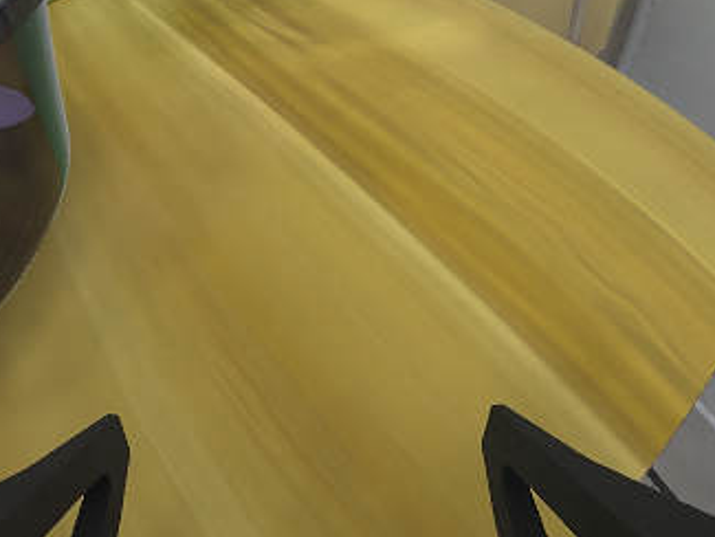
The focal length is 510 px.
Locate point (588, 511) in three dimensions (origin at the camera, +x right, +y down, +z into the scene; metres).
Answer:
(0.038, 0.039, 0.070)

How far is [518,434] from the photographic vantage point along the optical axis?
9.9 centimetres

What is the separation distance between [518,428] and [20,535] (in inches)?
3.79

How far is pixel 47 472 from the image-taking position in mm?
76

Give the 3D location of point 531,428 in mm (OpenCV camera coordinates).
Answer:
(37, 33, 99)

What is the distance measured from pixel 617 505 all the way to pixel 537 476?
24 mm

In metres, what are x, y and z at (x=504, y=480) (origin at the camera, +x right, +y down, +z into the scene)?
(0.034, 0.048, 0.105)

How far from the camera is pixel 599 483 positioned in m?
0.074

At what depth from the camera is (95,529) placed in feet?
0.302

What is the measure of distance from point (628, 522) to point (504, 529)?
0.153ft

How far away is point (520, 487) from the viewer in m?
0.104

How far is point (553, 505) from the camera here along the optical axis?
0.269 ft

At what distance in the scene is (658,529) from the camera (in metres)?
0.058

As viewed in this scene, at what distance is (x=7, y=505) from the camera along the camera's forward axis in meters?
0.063

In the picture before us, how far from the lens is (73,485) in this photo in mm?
82
